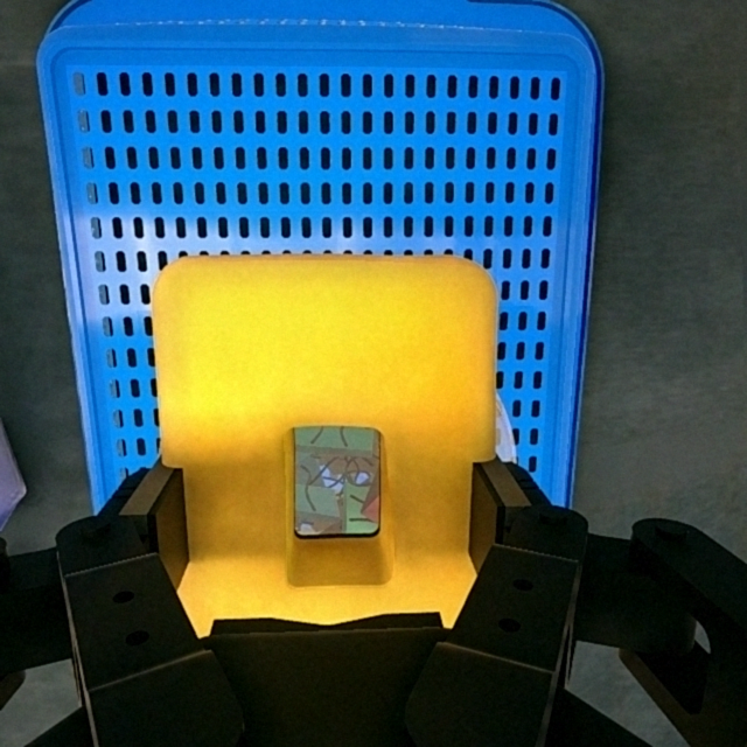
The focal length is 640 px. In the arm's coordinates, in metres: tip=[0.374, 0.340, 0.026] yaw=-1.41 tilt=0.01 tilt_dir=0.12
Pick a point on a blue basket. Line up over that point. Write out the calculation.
Blue basket: pixel (215, 33)
Where the gripper would land: (330, 454)
Offset right in the picture ≈ -0.038 m
Offset up in the picture ≈ 0.122 m
Picture right, in the arm's axes = (cos(yaw), sin(yaw)) = (cos(-1.41), sin(-1.41)) = (0.160, -0.987)
Picture up, in the arm's axes = (-sin(yaw), cos(yaw)) = (0.987, 0.160)
Move = offset right × picture right + offset up × picture up = -0.038 × (0.160, -0.987) + 0.122 × (0.987, 0.160) = (0.114, 0.057) m
Target = tip + move = (0.374, 0.340) + (0.114, 0.057) = (0.488, 0.397) m
Length of the move = √(0.114² + 0.057²) = 0.127 m
Lined up already (within 0.02 m)? 0.127 ≥ 0.02, so no
